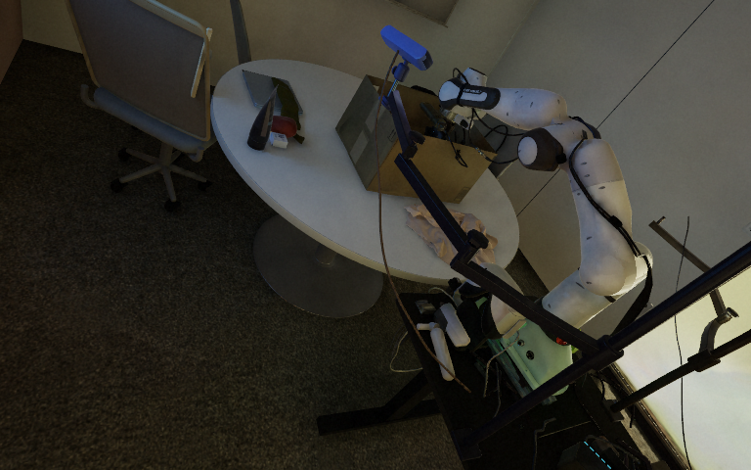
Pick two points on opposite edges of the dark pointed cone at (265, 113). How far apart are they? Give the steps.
Physical span: about 17.9 cm
Opposite edges: (257, 141), (274, 88)
Span in the image = sqrt((274 - 257)^2 + (141 - 88)^2) = 56 px
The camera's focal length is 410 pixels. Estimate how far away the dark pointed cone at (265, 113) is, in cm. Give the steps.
Distance = focal length * physical span / span in the image = 410 * 17.9 / 56 = 131.1 cm
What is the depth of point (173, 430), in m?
1.320
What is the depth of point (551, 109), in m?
1.028
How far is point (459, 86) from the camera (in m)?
1.251
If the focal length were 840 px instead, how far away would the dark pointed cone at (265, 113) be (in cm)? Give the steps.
Distance = focal length * physical span / span in the image = 840 * 17.9 / 56 = 268.5 cm
